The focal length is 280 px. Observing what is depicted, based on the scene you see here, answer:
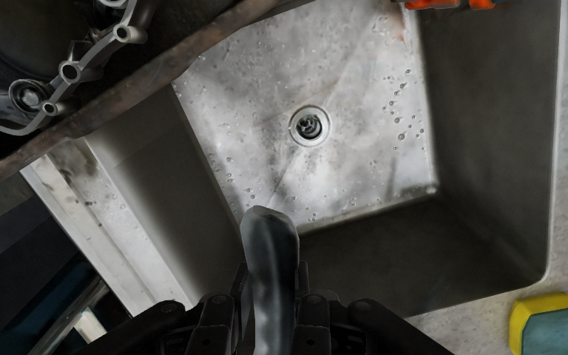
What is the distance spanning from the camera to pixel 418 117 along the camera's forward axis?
23.24 inches

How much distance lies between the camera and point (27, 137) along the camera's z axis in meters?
0.27

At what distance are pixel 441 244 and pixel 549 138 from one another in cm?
26.8

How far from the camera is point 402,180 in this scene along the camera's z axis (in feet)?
2.17

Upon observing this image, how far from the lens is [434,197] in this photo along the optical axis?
2.155 ft

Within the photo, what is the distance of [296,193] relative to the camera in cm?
66.7

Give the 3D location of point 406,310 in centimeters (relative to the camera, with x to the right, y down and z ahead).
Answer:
(18.9, 20.6, 43.9)

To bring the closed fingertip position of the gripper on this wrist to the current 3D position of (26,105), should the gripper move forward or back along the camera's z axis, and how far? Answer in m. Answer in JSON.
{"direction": "forward", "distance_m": 0.049}

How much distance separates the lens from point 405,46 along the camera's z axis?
537 mm

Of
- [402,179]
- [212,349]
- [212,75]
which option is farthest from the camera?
[402,179]

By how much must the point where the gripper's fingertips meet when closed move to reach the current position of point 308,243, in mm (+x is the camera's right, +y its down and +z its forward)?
(62, 97, 499)

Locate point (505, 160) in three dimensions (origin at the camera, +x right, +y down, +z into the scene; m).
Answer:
(0.318, -0.025, 0.408)

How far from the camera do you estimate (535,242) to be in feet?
1.32

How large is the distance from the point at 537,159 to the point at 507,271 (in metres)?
0.20

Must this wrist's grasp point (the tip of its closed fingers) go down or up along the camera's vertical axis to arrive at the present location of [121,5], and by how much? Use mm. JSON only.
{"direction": "up", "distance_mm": 177}

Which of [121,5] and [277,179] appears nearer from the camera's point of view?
[121,5]

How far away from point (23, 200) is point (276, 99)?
4.656ft

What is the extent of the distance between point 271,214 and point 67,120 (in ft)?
0.63

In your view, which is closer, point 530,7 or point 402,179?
point 530,7

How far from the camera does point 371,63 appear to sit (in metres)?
0.56

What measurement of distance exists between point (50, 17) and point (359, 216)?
2.033ft

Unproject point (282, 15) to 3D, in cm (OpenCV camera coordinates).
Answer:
(-0.2, -28.8, 50.6)

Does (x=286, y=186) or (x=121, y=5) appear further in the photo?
(x=286, y=186)

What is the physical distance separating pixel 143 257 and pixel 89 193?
10.3 centimetres

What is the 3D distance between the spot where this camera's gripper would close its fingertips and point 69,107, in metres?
0.20

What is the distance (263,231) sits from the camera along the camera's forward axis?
5.39 inches

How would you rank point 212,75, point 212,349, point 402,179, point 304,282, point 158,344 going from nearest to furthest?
1. point 212,349
2. point 158,344
3. point 304,282
4. point 212,75
5. point 402,179
